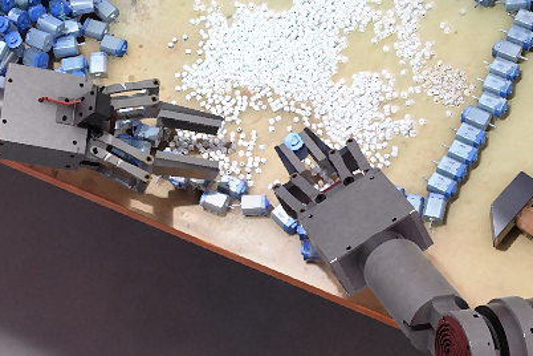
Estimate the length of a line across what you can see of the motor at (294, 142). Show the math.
Actual span ≈ 2.7 cm
Opposite edges: (287, 135), (307, 155)
Span in the image = √((307 − 287)² + (155 − 135)²) = 28 px
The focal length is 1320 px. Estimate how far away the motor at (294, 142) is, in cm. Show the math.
Distance = focal length × actual span ÷ span in the image = 1320 × 2.7 ÷ 28 = 127.3 cm
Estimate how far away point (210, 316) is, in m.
2.041
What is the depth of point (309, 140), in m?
1.221
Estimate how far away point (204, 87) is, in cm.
135.3
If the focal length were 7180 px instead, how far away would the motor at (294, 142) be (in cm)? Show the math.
Distance = focal length × actual span ÷ span in the image = 7180 × 2.7 ÷ 28 = 692.4 cm
